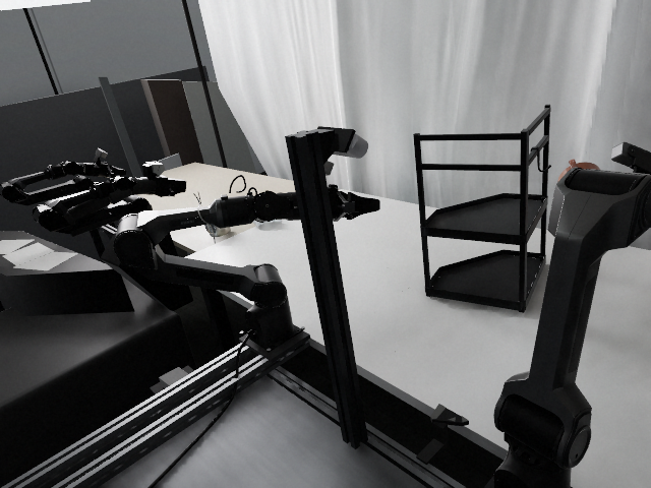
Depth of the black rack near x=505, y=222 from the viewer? approx. 104.9 centimeters
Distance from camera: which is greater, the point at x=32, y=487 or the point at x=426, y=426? the point at x=426, y=426
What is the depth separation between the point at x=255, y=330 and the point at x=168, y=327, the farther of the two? approx. 70.2 centimeters
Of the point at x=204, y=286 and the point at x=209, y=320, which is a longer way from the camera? the point at x=209, y=320
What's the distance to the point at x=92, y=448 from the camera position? approx. 86.0 centimeters
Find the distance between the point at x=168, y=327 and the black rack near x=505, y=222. approx. 122.7 centimeters
